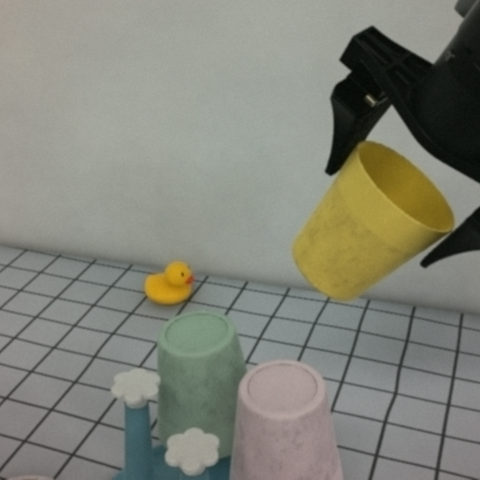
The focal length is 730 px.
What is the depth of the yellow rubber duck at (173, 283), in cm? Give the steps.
Real span: about 5.2 cm
Edges: (148, 297), (190, 274)
Apparent span = sqrt((190 - 148)^2 + (297 - 274)^2) = 48 px
Distance from the camera = focal length * real span / apparent span = 730 * 5.2 / 48 = 79.1 cm
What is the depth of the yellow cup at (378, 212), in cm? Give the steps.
Real span: about 10.4 cm
Edges: (309, 282), (421, 170)
Apparent span = sqrt((421 - 309)^2 + (282 - 170)^2) = 158 px
Distance from the camera = focal length * real span / apparent span = 730 * 10.4 / 158 = 48.1 cm
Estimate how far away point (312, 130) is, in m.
0.724
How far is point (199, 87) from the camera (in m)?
0.740
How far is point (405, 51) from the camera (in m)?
0.404
